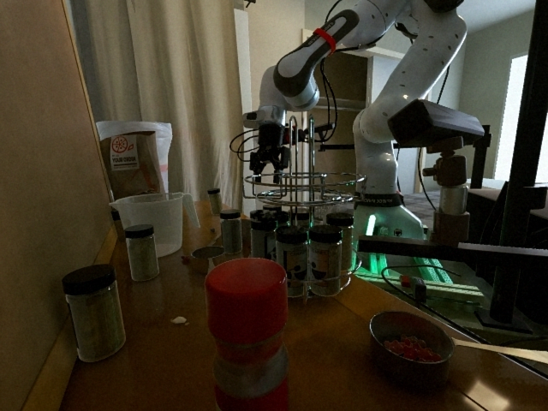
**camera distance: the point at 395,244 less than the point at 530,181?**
yes

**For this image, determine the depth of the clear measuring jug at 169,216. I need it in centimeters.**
50.8

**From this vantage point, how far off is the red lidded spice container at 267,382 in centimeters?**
15.2

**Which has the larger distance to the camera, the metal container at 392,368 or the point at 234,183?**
point at 234,183

